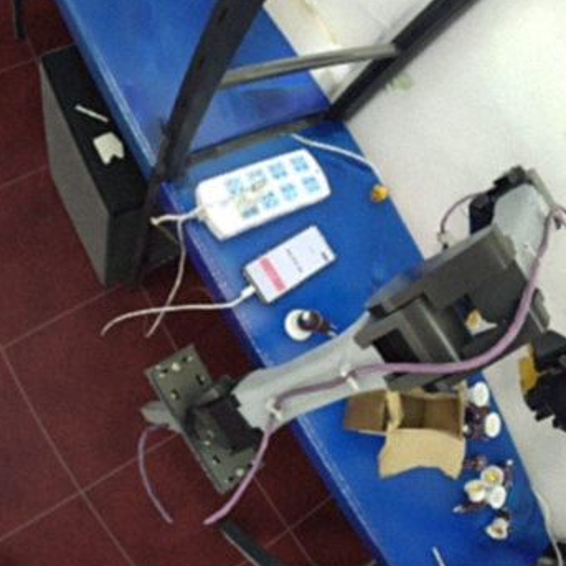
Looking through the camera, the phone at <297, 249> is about 0.756 m away.
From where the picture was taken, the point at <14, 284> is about 1.251 m away.
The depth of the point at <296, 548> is 1.382 m.
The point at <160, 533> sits 1.231 m from the camera.
